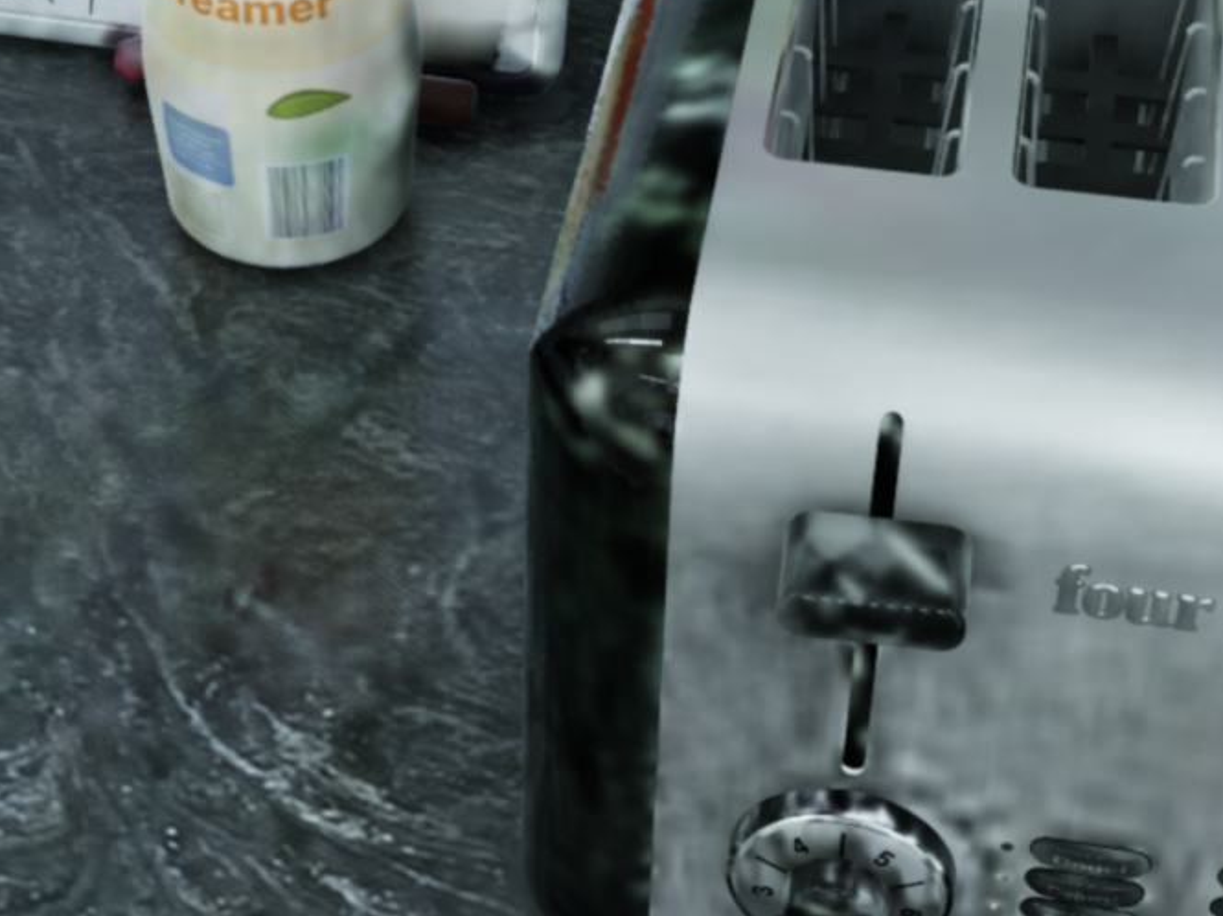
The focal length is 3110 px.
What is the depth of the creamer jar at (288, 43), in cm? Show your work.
Actual size ~ 7.9 cm
Edges: (141, 53), (420, 35)
Size in pixels = sqrt((420 - 141)**2 + (53 - 35)**2) = 280 px
Distance from the camera = focal length * actual size / size in pixels = 3110 * 7.9 / 280 = 87.7 cm
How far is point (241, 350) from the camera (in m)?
0.89
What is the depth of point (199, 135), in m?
0.88
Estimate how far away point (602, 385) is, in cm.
61.5
